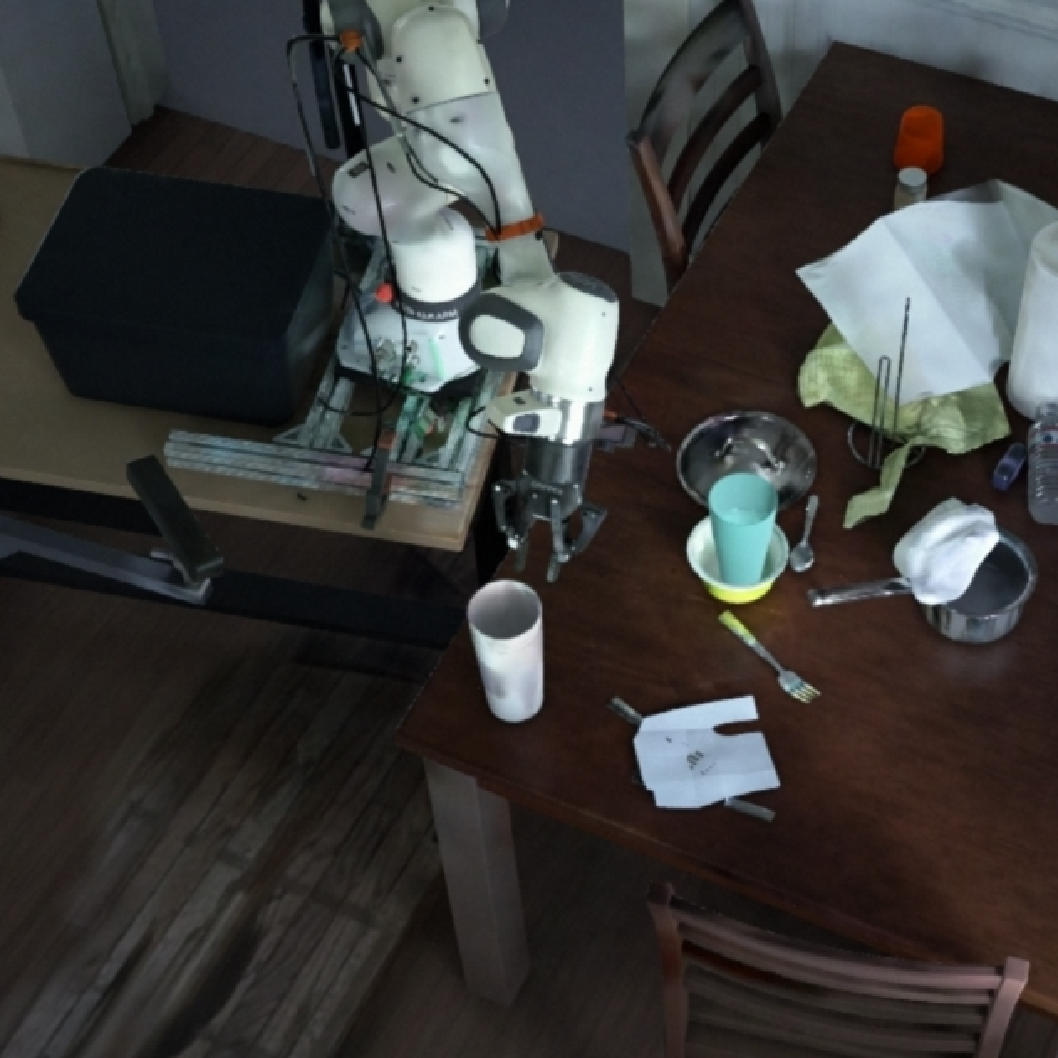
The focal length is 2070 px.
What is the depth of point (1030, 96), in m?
3.352
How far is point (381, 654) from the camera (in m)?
3.630
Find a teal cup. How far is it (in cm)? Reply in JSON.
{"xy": [733, 534], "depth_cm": 262.7}
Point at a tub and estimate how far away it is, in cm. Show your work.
Position in the image: (240, 285)
Edge pixels: (23, 273), (333, 317)
Size in the image = √((333 - 23)² + (317 - 273)²) = 313 px
True size ≈ 43.5 cm
Depth = focal length × true size / size in the image = 2070 × 43.5 / 313 = 287.7 cm
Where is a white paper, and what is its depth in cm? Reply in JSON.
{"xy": [959, 260], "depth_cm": 298.5}
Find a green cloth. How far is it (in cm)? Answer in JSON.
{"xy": [975, 426], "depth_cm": 289.0}
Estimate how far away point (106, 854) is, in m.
3.396
